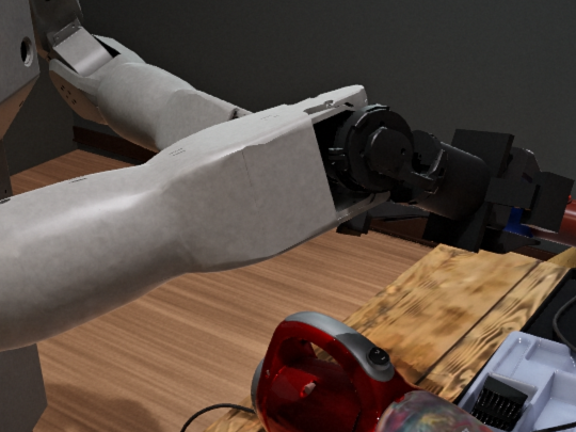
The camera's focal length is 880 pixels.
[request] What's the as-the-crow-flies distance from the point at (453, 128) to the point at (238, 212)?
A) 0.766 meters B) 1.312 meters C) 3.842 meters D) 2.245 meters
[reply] D
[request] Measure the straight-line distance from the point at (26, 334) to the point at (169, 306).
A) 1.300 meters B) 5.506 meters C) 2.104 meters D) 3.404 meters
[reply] C
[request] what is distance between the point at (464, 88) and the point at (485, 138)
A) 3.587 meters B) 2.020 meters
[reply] B
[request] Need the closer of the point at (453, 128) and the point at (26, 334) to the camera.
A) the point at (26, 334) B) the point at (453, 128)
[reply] A
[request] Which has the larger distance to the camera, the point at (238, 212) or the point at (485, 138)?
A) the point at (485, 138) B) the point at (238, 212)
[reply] A
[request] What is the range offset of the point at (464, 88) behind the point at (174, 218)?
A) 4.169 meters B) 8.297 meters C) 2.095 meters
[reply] C
